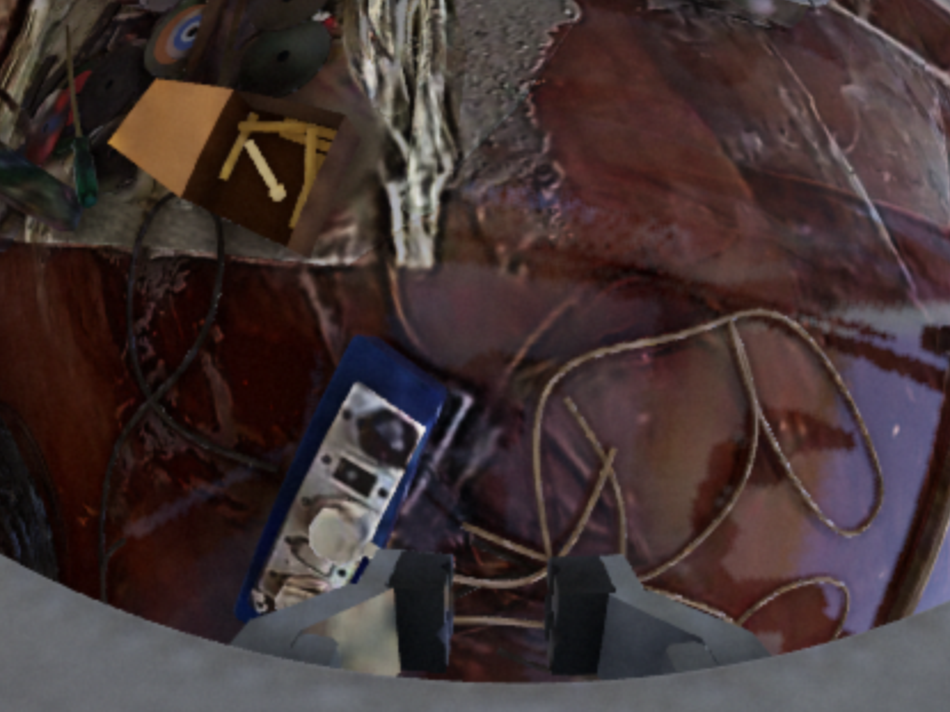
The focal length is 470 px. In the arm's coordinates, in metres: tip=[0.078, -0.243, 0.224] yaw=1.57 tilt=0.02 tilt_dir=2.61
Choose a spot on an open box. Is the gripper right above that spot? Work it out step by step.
Open box: at (193, 159)
Going straight down, the gripper lands at: (495, 410)
Offset right in the image ≈ -0.239 m
Offset up in the image ≈ 0.185 m
Image right, in the arm's axes = (cos(yaw), sin(yaw)) = (cos(1.57), sin(1.57)) = (0.001, 1.000)
Image up, in the arm's axes = (-sin(yaw), cos(yaw)) = (-1.000, 0.001)
Move = offset right × image right + offset up × image up = -0.239 × (0.001, 1.000) + 0.185 × (-1.000, 0.001) = (-0.185, -0.239) m
New position = tip + move = (0.078, -0.243) + (-0.185, -0.239) = (-0.107, -0.482) m
Distance to move = √((-0.185)² + (-0.239)²) = 0.302 m
Lined up (within 0.02 m)? 0.302 ≥ 0.02, so no
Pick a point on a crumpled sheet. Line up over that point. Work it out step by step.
Crumpled sheet: at (362, 51)
Going straight down, the gripper lands at: (495, 410)
Offset right in the image ≈ -0.122 m
Offset up in the image ≈ 0.286 m
Image right, in the arm's axes = (cos(yaw), sin(yaw)) = (cos(1.57), sin(1.57)) = (0.001, 1.000)
Image up, in the arm's axes = (-sin(yaw), cos(yaw)) = (-1.000, 0.001)
Move = offset right × image right + offset up × image up = -0.122 × (0.001, 1.000) + 0.286 × (-1.000, 0.001) = (-0.286, -0.122) m
New position = tip + move = (0.078, -0.243) + (-0.286, -0.122) = (-0.208, -0.365) m
Distance to move = √((-0.286)² + (-0.122)²) = 0.311 m
Lined up before moving (within 0.02 m)? 0.311 ≥ 0.02, so no
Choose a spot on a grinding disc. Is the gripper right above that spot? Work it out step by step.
Grinding disc: at (266, 62)
Going straight down, the gripper lands at: (495, 410)
Offset right in the image ≈ -0.218 m
Offset up in the image ≈ 0.296 m
Image right, in the arm's axes = (cos(yaw), sin(yaw)) = (cos(1.57), sin(1.57)) = (0.001, 1.000)
Image up, in the arm's axes = (-sin(yaw), cos(yaw)) = (-1.000, 0.001)
Move = offset right × image right + offset up × image up = -0.218 × (0.001, 1.000) + 0.296 × (-1.000, 0.001) = (-0.296, -0.218) m
New position = tip + move = (0.078, -0.243) + (-0.296, -0.218) = (-0.218, -0.461) m
Distance to move = √((-0.296)² + (-0.218)²) = 0.368 m
Lined up (within 0.02 m)? 0.368 ≥ 0.02, so no
